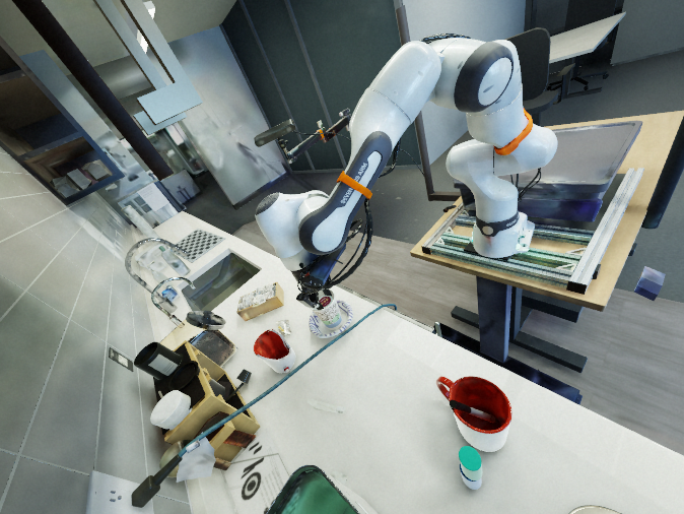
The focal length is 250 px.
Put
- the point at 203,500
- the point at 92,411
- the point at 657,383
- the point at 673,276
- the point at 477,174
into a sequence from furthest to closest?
the point at 673,276 → the point at 657,383 → the point at 477,174 → the point at 203,500 → the point at 92,411

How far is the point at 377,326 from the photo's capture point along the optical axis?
74.1cm

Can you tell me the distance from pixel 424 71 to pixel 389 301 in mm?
1643

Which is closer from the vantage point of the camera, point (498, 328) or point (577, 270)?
point (577, 270)

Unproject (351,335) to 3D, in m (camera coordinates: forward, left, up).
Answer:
(0.745, -0.025, -0.239)

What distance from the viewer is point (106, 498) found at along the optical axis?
31.9 cm

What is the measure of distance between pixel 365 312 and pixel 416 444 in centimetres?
36.3

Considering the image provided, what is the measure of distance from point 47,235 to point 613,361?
2.400 meters

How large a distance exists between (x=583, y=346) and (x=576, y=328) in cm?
10.6

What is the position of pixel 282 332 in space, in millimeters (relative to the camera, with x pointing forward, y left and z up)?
(827, 207, -260)

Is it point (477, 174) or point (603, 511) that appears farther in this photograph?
point (477, 174)

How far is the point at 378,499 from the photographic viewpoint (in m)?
0.453

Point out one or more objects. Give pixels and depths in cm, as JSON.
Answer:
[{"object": "black canister", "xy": [167, 361], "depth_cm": 58.6}, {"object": "short white cylinder", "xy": [168, 409], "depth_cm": 47.4}, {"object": "wooden organizer", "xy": [203, 401], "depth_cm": 50.2}]

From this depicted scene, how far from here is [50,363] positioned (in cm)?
41.6

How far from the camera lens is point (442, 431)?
0.502 m

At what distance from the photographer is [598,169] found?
839 millimetres

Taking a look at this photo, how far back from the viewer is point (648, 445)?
41.3 cm

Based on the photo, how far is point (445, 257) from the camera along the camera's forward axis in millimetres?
1038
